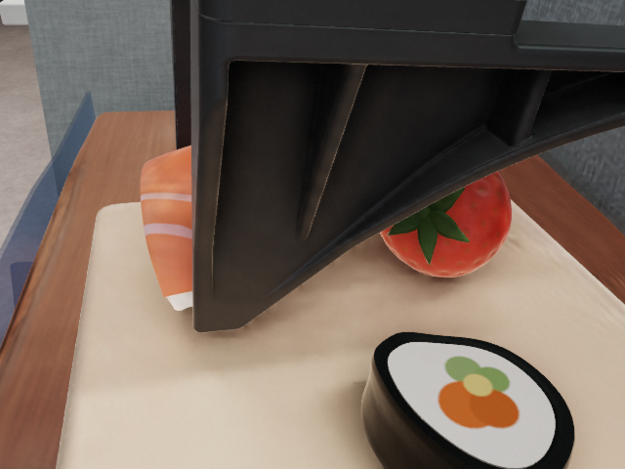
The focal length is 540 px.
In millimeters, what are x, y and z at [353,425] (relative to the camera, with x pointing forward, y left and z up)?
(121, -9, -43)

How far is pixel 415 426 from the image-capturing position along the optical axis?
0.328 ft

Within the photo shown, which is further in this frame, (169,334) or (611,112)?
(169,334)

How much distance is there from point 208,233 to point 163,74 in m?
0.521

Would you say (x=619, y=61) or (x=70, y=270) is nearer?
(x=619, y=61)

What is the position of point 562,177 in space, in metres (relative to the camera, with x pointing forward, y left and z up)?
(0.466, -0.214, 0.049)

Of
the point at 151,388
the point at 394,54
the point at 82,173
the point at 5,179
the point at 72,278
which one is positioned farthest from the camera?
the point at 5,179

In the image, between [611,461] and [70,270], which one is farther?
[70,270]

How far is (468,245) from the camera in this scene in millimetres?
145

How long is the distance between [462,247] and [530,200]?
0.311m

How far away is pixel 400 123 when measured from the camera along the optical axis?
10.9 cm

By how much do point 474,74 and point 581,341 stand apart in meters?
0.083

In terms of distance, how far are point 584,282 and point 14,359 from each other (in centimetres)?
25.9

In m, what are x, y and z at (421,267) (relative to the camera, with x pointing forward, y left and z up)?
(0.155, -0.031, -0.009)

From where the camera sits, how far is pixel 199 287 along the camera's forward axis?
0.121m

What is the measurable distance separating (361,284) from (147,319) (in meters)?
0.062

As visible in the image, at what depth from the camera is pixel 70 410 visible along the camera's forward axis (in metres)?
0.121

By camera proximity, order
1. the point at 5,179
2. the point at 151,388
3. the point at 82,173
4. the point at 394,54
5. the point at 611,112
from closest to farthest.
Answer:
the point at 394,54
the point at 611,112
the point at 151,388
the point at 82,173
the point at 5,179

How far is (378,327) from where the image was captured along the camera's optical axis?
14.7 cm

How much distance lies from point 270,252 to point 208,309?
21 mm

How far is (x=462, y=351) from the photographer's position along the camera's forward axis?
116 millimetres

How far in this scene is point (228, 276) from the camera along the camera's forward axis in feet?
0.402

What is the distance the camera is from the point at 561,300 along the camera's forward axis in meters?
0.161
